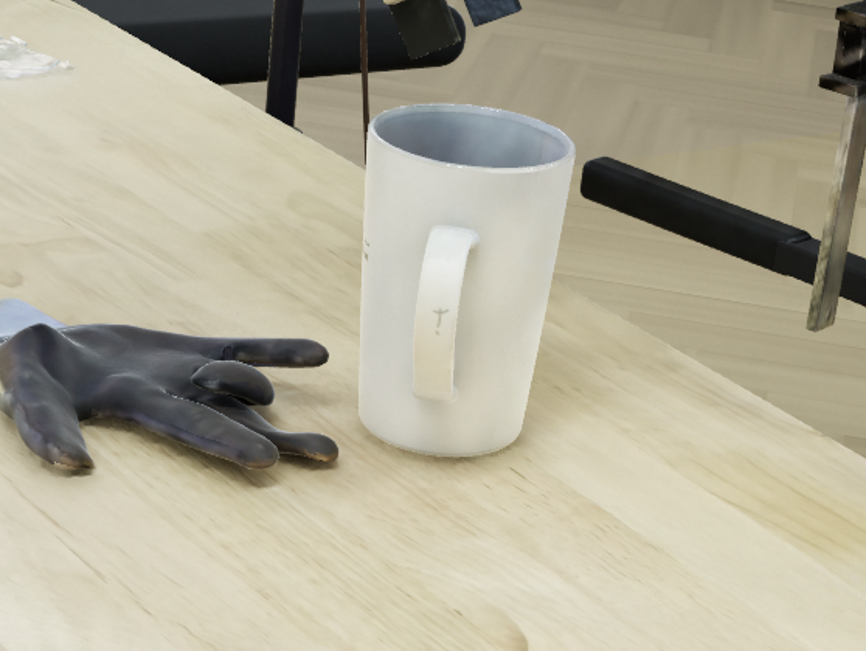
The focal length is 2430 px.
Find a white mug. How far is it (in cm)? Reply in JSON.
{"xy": [455, 378], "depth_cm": 97.4}
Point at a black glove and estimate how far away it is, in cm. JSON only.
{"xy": [78, 364], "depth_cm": 99.0}
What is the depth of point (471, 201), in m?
0.945
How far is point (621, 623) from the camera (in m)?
0.878
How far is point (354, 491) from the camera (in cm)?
95.2
